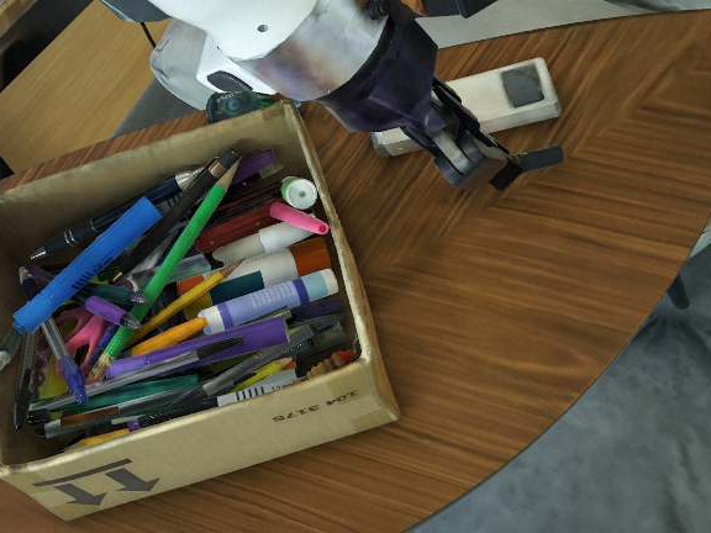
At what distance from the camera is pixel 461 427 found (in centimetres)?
68.3

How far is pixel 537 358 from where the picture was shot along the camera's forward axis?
69.5 centimetres

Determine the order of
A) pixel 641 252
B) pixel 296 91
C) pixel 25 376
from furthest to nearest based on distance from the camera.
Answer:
1. pixel 641 252
2. pixel 25 376
3. pixel 296 91

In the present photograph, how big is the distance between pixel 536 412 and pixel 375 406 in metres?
0.10

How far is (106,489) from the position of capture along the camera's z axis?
0.66 meters

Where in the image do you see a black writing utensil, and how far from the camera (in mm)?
(225, 161), 707 mm

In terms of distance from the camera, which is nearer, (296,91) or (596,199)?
(296,91)

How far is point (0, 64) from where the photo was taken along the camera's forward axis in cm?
133.1

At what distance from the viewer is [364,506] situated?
2.198 feet

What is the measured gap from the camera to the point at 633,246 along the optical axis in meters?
0.72

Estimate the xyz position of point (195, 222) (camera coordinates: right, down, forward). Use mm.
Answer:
(-105, -29, 698)

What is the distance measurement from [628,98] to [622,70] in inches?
0.99

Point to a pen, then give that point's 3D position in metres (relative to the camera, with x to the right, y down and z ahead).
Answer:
(73, 378), at (-0.177, 0.070, 0.664)

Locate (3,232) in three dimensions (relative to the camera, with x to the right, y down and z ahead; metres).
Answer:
(-0.244, -0.024, 0.732)

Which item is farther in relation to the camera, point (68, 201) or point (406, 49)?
point (68, 201)

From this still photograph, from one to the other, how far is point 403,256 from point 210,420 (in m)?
0.21

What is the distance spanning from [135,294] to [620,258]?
0.32 m

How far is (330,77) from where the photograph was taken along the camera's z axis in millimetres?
569

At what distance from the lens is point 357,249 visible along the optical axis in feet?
2.49

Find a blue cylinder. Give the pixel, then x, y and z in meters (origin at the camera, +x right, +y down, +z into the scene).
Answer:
[115, 242], at (-0.159, -0.016, 0.700)
